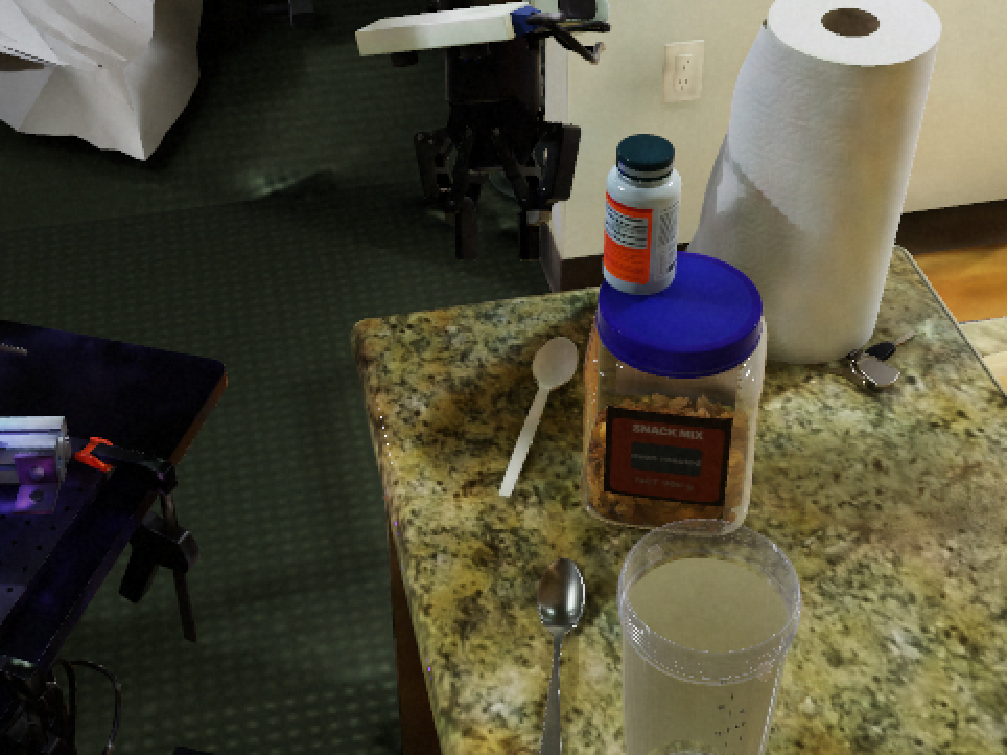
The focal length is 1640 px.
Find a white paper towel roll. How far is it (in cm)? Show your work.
Pixel: (838, 55)
Edges: (720, 147), (906, 190)
Size in pixels = √((906 - 720)² + (190 - 147)²) = 191 px
Physical size ≈ 14.9 cm
Depth = focal length · physical size / size in pixels = 1640 · 14.9 / 191 = 127.9 cm
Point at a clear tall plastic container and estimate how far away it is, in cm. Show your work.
Pixel: (732, 638)
Edges: (623, 670), (782, 670)
Size in pixels = 782 - 623 = 159 px
Physical size ≈ 8.8 cm
Depth = focal length · physical size / size in pixels = 1640 · 8.8 / 159 = 90.8 cm
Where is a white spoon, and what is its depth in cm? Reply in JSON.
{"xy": [554, 352], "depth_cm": 133.2}
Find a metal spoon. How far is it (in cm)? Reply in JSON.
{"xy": [565, 592], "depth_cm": 112.6}
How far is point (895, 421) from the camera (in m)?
1.28
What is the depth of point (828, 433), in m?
1.26
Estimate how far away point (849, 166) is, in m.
1.22
